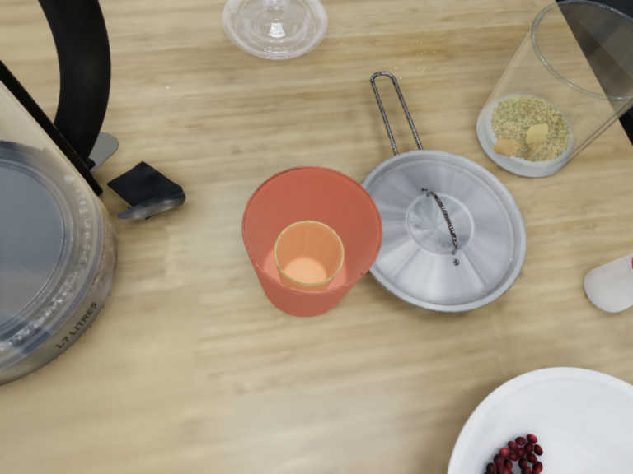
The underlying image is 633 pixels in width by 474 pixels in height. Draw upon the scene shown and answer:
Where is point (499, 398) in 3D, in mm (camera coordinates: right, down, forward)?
(99, 88, 247)

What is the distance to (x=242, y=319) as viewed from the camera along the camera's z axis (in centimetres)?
30.2

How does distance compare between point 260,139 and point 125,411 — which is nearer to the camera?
point 125,411

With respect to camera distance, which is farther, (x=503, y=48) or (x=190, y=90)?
(x=503, y=48)

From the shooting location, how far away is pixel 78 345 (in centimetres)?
28.7

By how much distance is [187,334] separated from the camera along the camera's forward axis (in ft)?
0.967

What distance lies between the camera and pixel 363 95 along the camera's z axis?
1.269ft

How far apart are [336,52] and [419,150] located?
0.137m

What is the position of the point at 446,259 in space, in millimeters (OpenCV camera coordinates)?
(85, 15, 299)

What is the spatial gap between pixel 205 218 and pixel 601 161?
32.5 centimetres

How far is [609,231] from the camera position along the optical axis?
352 millimetres

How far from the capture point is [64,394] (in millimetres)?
275

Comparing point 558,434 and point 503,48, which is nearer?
point 558,434

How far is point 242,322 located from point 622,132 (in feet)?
1.178

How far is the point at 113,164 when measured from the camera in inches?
13.39

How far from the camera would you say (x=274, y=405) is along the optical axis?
0.282m

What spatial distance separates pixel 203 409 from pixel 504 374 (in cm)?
19.5
